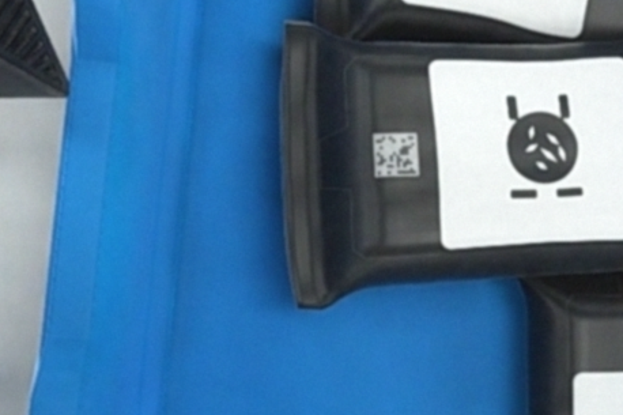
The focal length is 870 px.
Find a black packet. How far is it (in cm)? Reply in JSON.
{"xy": [503, 155], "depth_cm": 25.2}
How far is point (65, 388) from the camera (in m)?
0.193
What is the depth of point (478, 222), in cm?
24.7
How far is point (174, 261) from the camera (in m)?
0.269
